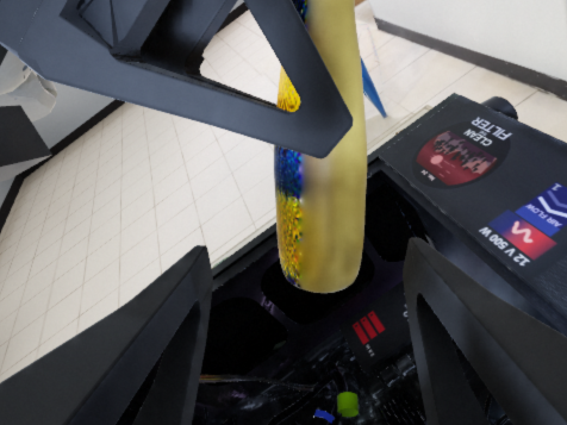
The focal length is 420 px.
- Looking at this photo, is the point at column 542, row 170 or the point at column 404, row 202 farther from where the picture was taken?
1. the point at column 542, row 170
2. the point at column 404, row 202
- 2.
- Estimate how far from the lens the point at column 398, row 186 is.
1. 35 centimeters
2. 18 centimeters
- 1.
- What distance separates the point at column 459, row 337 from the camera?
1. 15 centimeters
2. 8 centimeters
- 2.
